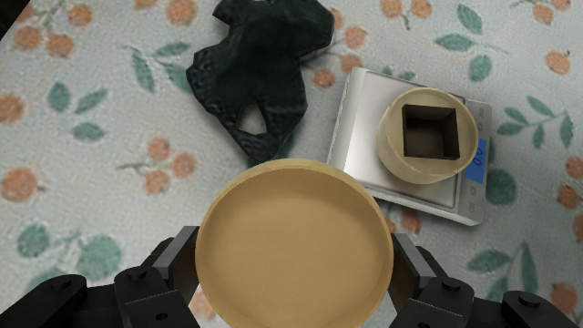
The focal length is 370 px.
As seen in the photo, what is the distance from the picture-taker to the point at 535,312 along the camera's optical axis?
9.3 cm

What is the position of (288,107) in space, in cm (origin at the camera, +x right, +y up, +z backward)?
(-0.2, 4.2, -27.4)

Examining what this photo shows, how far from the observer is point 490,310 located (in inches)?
4.02

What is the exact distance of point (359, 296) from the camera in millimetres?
149

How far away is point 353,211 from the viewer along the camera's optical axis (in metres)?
0.142

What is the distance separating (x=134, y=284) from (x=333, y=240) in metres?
0.074

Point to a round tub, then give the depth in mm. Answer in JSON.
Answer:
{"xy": [429, 148], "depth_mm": 280}

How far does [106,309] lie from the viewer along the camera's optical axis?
0.099 meters

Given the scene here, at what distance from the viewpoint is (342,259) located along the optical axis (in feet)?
0.478

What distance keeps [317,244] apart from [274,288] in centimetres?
2.6

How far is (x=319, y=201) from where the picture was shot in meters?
0.141

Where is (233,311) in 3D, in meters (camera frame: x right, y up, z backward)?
(-0.024, -0.060, -0.150)

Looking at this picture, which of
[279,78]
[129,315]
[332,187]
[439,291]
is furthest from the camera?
[279,78]

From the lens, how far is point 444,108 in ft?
0.880

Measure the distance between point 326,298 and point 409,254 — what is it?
0.042 m

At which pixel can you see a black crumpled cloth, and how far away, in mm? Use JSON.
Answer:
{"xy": [271, 59], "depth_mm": 306}

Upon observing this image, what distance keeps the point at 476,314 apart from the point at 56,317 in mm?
107

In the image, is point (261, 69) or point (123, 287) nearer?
point (123, 287)
